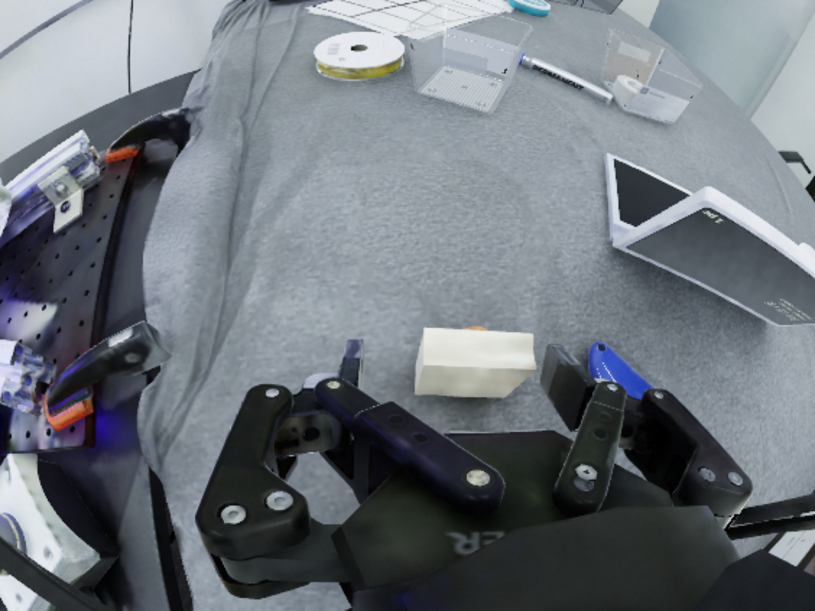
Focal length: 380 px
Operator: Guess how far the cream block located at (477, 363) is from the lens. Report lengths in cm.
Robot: 16.2 centimeters
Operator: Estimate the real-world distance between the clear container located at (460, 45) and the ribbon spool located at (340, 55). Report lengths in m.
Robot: 0.149 meters
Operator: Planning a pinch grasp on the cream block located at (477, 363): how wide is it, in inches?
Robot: 2.2 inches
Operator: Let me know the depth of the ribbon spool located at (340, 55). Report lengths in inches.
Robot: 13.0 inches
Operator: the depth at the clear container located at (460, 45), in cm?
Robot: 25.0 centimeters
